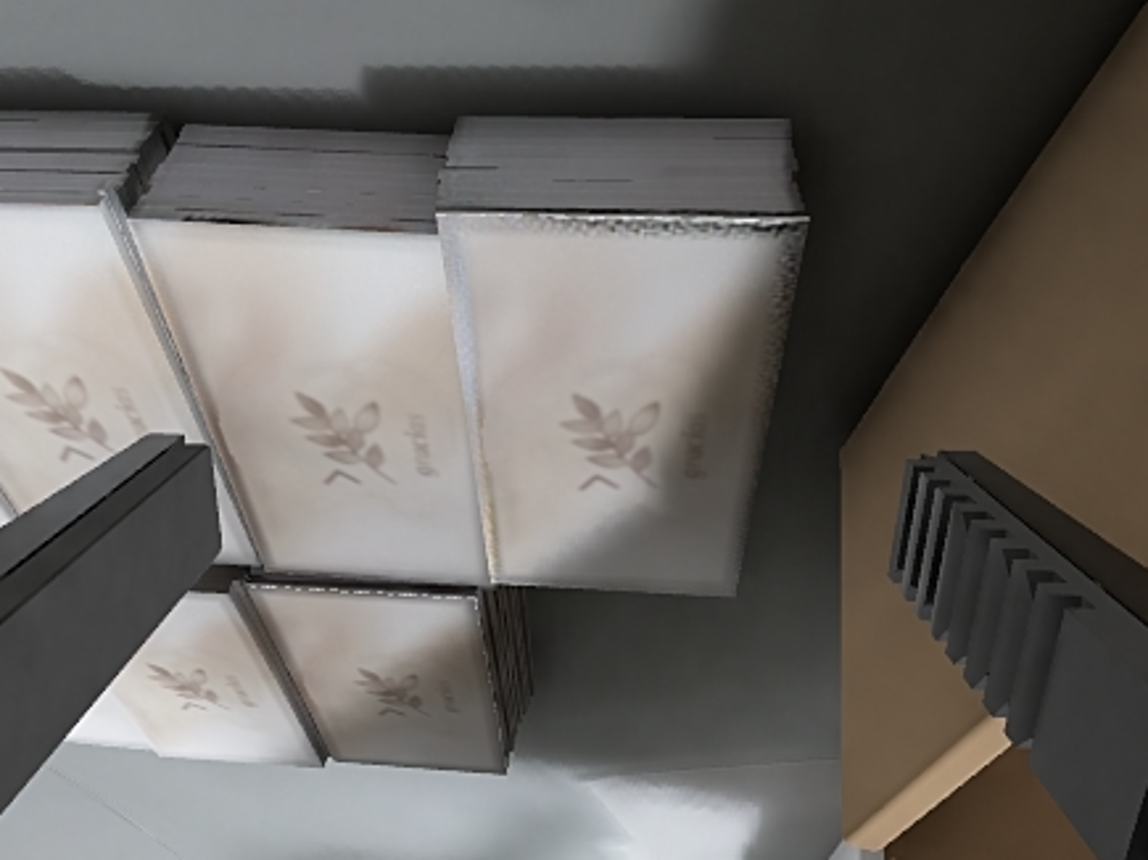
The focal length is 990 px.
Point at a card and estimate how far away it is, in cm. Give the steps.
Location: (597, 407)
Edges: (464, 399), (772, 406)
Apparent size = sqrt((772 - 464)^2 + (406 - 399)^2) = 308 px
True size: about 5.1 cm
Distance from the camera = focal length * true size / apparent size = 990 * 5.1 / 308 = 16.4 cm
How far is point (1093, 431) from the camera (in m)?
0.115
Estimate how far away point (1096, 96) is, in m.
0.138
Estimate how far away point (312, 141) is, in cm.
15.6
